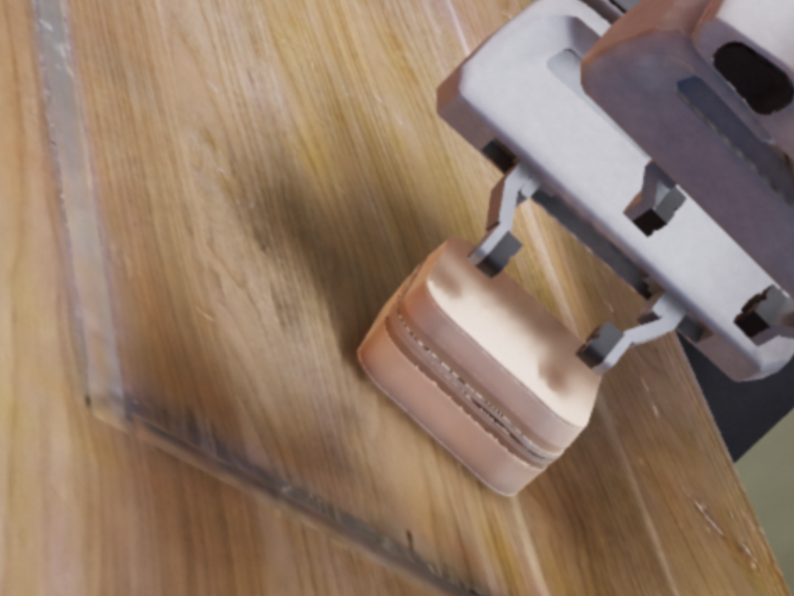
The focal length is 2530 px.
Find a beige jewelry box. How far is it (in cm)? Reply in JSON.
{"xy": [476, 334], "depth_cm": 112.6}
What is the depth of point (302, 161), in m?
1.280
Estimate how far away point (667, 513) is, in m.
1.269
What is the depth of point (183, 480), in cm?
95.7
